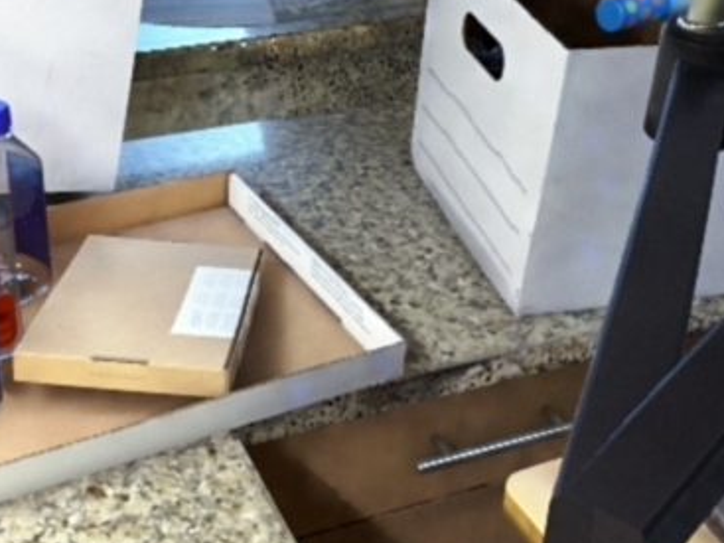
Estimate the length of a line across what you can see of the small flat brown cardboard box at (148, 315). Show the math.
Real size ≈ 16.8 cm
Endpoints: (41, 307), (250, 323)
Size in the image = √((250 - 41)² + (323 - 307)²) = 210 px
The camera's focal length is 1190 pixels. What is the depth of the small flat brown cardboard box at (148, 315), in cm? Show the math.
Depth = focal length × real size / size in the image = 1190 × 16.8 / 210 = 95.2 cm
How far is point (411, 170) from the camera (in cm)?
128.9
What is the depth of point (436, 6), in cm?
118.2
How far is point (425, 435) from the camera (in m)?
1.09
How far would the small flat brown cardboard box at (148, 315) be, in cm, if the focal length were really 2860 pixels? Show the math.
Depth = focal length × real size / size in the image = 2860 × 16.8 / 210 = 228.8 cm
